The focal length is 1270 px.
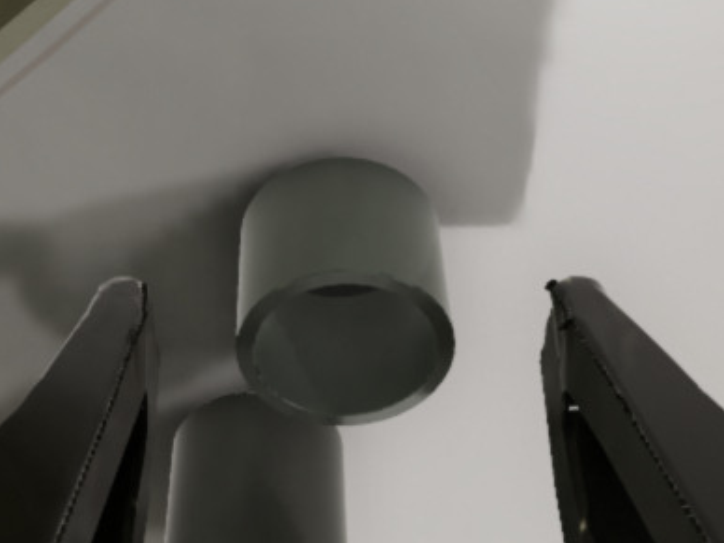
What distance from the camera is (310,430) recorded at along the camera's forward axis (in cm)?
18.5

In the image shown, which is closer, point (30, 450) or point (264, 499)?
point (30, 450)

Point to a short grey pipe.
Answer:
(396, 338)

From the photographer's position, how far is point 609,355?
12.8cm

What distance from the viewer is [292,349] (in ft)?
0.54

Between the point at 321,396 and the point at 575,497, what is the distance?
3.6 centimetres

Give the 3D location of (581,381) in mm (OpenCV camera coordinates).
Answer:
(23, 11, 133)

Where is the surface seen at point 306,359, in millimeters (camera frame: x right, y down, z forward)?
(-7, 11, 164)

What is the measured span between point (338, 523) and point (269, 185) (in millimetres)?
50

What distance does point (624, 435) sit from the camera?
119 mm

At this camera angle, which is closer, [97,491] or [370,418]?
[97,491]

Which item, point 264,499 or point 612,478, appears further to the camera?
point 264,499

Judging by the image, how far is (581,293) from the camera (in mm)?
141

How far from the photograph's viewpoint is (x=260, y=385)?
0.505ft

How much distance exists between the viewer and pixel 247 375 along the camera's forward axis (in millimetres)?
153

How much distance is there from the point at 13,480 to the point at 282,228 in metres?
0.06

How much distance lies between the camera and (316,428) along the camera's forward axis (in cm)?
18.6
